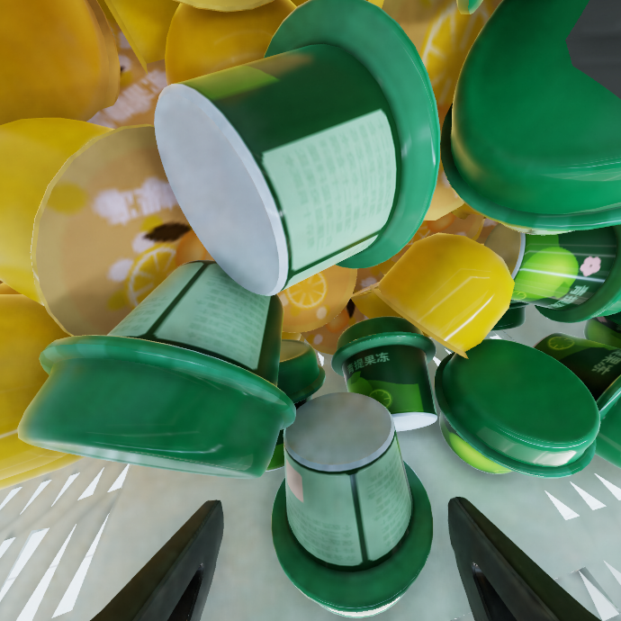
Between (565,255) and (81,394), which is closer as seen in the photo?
(81,394)

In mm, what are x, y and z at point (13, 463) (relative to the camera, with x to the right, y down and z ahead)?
(-75, 39, 66)

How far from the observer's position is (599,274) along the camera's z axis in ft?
0.308

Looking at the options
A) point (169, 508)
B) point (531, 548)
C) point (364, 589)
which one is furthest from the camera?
point (169, 508)

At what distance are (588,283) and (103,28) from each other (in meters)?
0.197

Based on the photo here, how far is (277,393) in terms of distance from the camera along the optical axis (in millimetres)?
54

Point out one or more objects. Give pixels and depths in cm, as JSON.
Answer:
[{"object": "green jelly cup", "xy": [357, 131], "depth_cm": 4.2}]

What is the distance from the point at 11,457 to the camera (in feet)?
0.212

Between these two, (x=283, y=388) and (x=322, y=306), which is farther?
(x=322, y=306)

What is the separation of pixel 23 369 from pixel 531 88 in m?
0.131

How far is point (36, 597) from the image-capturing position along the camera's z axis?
1.470ft

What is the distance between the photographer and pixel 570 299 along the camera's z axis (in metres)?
0.104

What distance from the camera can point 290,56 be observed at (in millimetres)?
43

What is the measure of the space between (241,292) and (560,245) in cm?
13.1

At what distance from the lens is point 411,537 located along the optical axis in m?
0.076

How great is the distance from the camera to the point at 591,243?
0.094 m

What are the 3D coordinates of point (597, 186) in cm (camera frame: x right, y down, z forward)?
(5.2, -2.3, 4.1)

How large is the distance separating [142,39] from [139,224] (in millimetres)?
61
